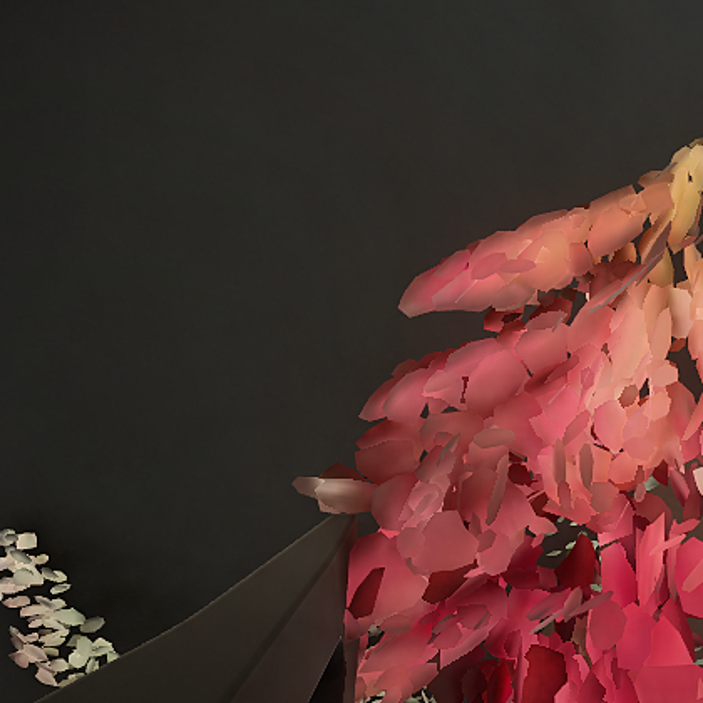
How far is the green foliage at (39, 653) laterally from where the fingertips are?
Left 4.6 inches.
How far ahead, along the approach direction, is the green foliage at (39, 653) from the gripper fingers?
2.6 inches.
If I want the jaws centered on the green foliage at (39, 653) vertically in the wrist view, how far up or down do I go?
Down 3.3 inches.
